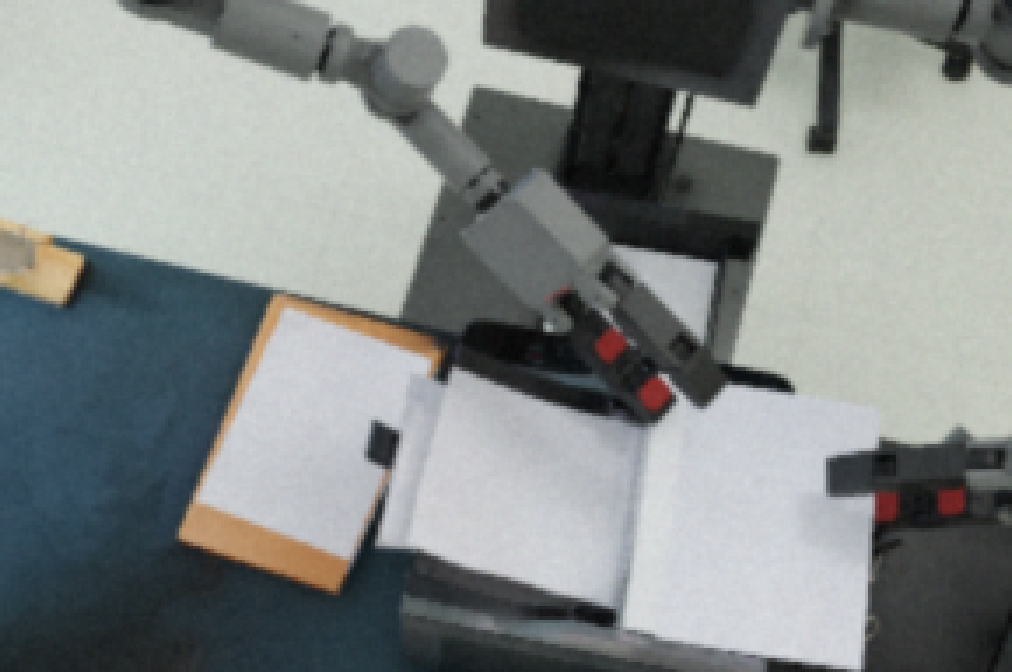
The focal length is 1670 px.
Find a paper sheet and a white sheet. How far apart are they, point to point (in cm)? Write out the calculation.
Paper sheet: at (295, 481), depth ~ 216.6 cm
White sheet: at (506, 460), depth ~ 185.1 cm
Offset across the image ~ 23.9 cm
Depth offset = 216.6 - 185.1 = 31.5 cm
Distance = sqrt(offset across the image**2 + depth offset**2) = sqrt(23.9**2 + 31.5**2) = 39.5 cm
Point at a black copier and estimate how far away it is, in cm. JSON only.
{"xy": [502, 642], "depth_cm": 186.6}
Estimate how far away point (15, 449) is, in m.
2.218
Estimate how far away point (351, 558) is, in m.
2.133
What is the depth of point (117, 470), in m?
2.201
